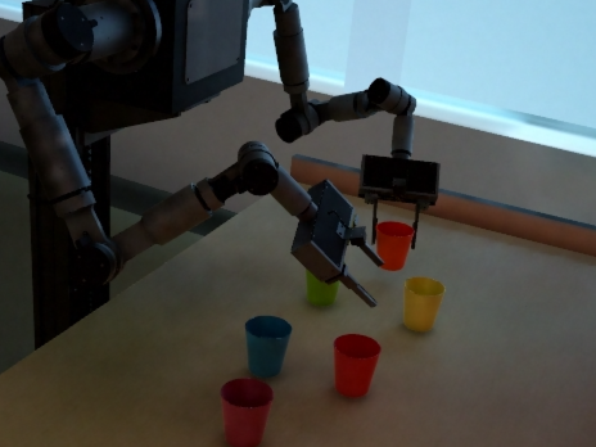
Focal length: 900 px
Q1. Depth estimate for the blue plastic cup seen at (275, 329), please. Tell me briefly.
A1. Looks like 1.50 meters.

Q2. Can you tell me which is farther away, the yellow plastic cup seen at (427, 296) or the red plastic cup seen at (359, 365)? Tell me briefly.
A2. The farther one is the yellow plastic cup.

Q3. Kindly provide the distance between the spot at pixel (470, 236) and the yellow plastic cup seen at (427, 296). Tell me briefly.
A3. Straight line: 0.52 meters.

Q4. what is distance of the magenta plastic cup seen at (252, 400) to the camera
Tell me briefly.
A4. About 1.32 meters.

Q5. Okay, how far behind the spot at pixel (409, 416) does the orange-red plastic cup seen at (389, 243) sit? Tell me briefly.
A5. by 0.37 meters

Q6. Given the spot at pixel (470, 236) and the spot at pixel (442, 307), return the one farther from the camera. Tell me briefly.
A6. Farther: the spot at pixel (470, 236)

